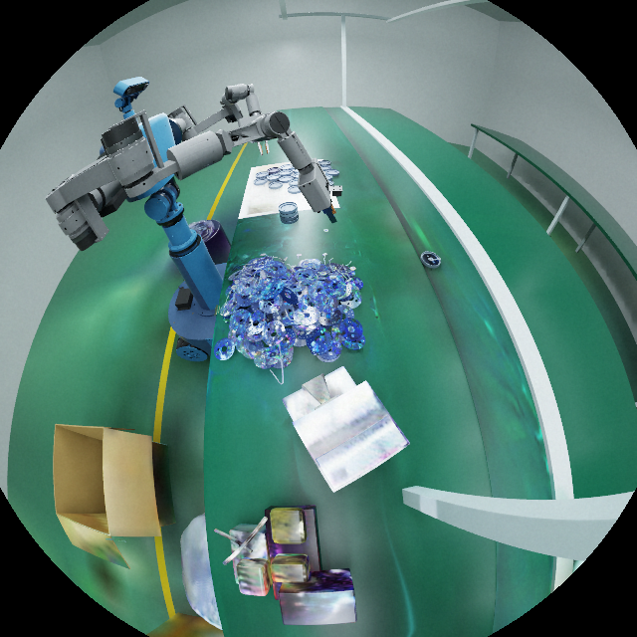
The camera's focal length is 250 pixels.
The spot at pixel x=519, y=297 vs the white rectangular sheet at pixel x=268, y=199, which is nearer the lens?

The spot at pixel x=519, y=297

Compared with the silver-white block at pixel x=356, y=436, is the spot at pixel x=487, y=175 closer to the camera? Write 1 for yes and 0 for no.

0

Is the pale grey rail at pixel x=486, y=511 farther from the camera than the spot at pixel x=434, y=454, or is it the other way around?

The spot at pixel x=434, y=454

what is distance of the spot at pixel x=228, y=226 to the camera
A rough figure will do.

About 205 centimetres

By how much does the camera's distance to the spot at pixel x=190, y=327 exceed its distance to the spot at pixel x=433, y=373? A rough figure will do.

About 65 centimetres

Depth estimate for the spot at pixel x=360, y=553, please. A rough figure will do.

About 30 centimetres

Please give distance of the silver-white block at pixel x=356, y=436 from the spot at pixel x=519, y=297. A rough figure will do.

About 68 centimetres

